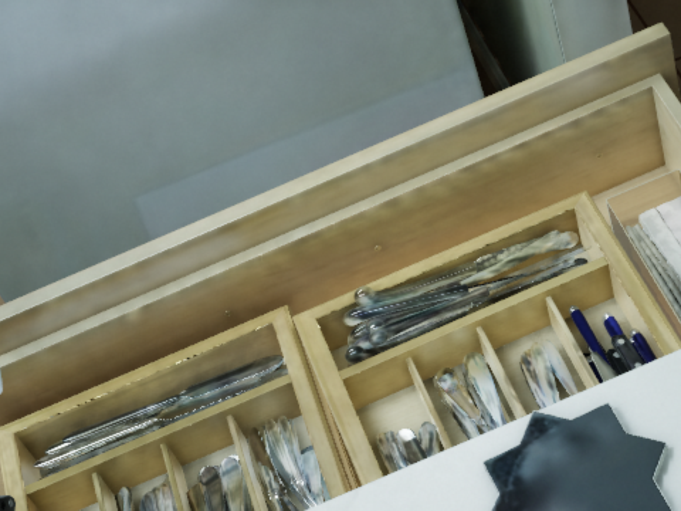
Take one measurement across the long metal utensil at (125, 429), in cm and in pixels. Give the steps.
Physical size ≈ 22.9 cm
Edges: (32, 465), (260, 379)
Apparent size = √((260 − 32)² + (465 − 379)²) = 244 px
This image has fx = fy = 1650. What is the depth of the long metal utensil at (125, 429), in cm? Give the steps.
Depth = focal length × physical size ÷ apparent size = 1650 × 22.9 ÷ 244 = 154.9 cm
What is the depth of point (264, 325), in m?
1.548
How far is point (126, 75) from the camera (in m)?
2.127
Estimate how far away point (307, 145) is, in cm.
231.3
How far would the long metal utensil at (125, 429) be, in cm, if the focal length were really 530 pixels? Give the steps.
Depth = focal length × physical size ÷ apparent size = 530 × 22.9 ÷ 244 = 49.7 cm
